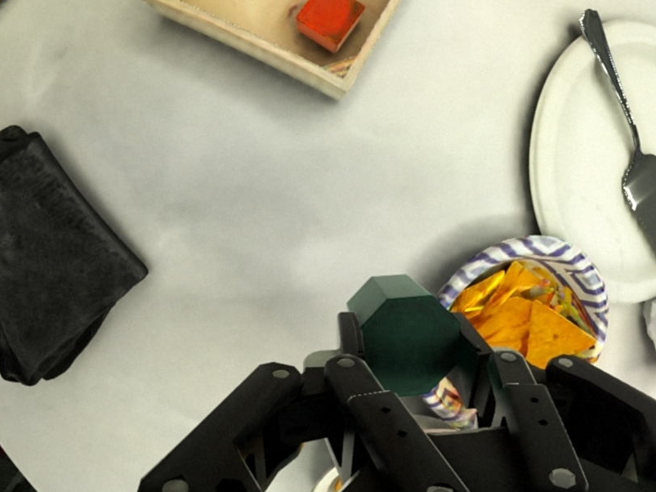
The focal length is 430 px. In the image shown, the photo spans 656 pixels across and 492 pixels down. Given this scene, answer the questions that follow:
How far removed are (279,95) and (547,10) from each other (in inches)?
7.78

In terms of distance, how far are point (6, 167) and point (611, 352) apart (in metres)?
0.48

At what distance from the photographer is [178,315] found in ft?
0.96

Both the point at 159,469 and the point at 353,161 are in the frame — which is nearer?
the point at 159,469

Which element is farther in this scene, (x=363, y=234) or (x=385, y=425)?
(x=363, y=234)

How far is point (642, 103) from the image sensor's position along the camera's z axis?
262mm

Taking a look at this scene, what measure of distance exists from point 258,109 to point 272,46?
69mm

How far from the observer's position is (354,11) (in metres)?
0.22

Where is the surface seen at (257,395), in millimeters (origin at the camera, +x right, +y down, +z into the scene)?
(-17, 36, 101)

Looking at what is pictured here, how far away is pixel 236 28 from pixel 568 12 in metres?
0.23

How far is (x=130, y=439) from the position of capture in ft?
1.05

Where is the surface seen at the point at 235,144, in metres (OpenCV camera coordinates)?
(-0.058, -0.064, 0.264)

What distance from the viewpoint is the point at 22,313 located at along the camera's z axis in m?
0.25

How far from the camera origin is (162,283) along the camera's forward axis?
28.6 cm

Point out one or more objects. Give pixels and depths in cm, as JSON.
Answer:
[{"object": "black towel", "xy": [20, 213], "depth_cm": 22.8}, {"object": "red block", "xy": [316, 23], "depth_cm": 21.7}, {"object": "corn chip", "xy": [509, 287], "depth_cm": 27.7}, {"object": "metal utensil", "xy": [644, 192], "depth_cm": 27.2}]

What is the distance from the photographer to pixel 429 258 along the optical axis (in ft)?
0.95

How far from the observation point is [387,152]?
26.9 cm

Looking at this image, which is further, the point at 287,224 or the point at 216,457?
the point at 287,224
